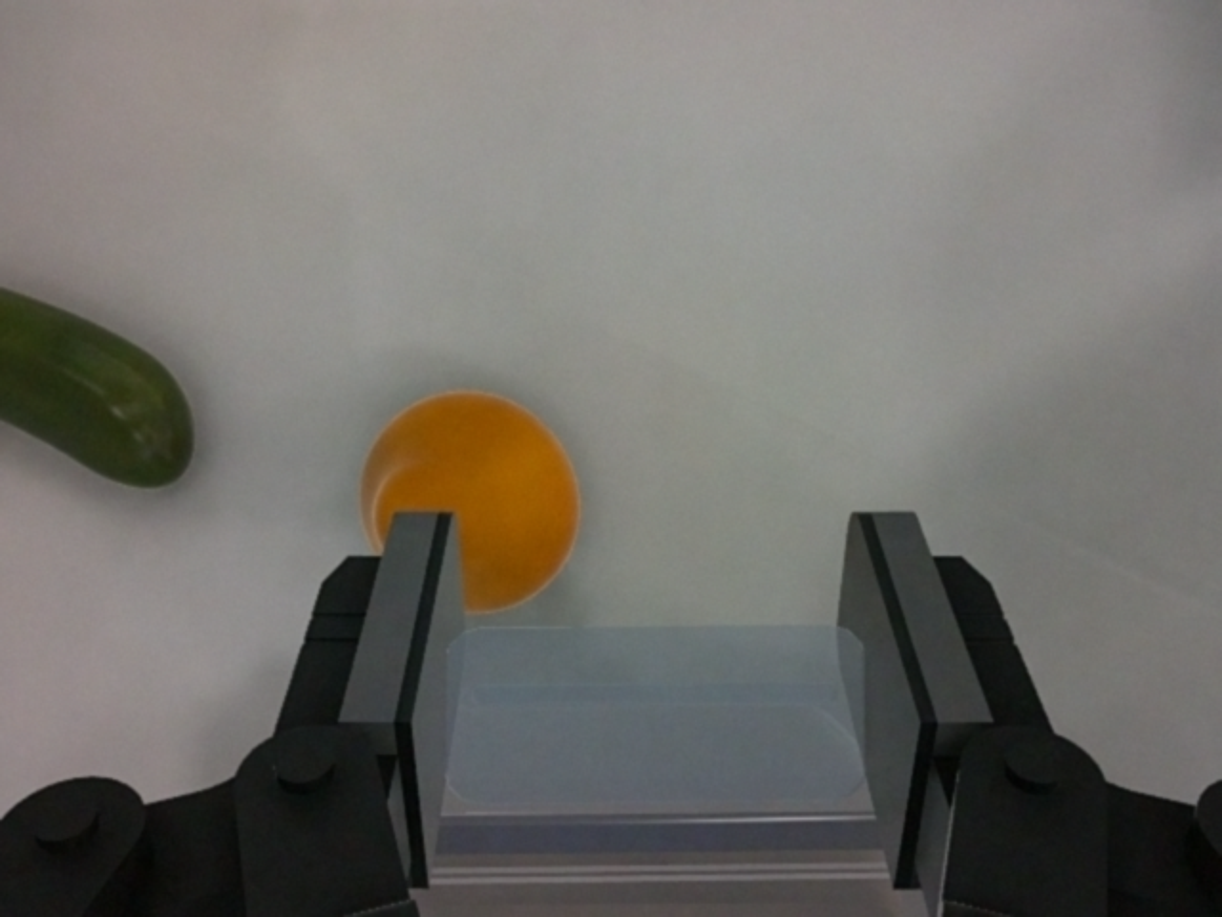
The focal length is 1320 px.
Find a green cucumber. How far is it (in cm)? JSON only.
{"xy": [42, 369], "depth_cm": 41.0}
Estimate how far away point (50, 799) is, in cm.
10.9
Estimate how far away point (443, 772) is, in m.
0.141
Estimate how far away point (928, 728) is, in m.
0.119
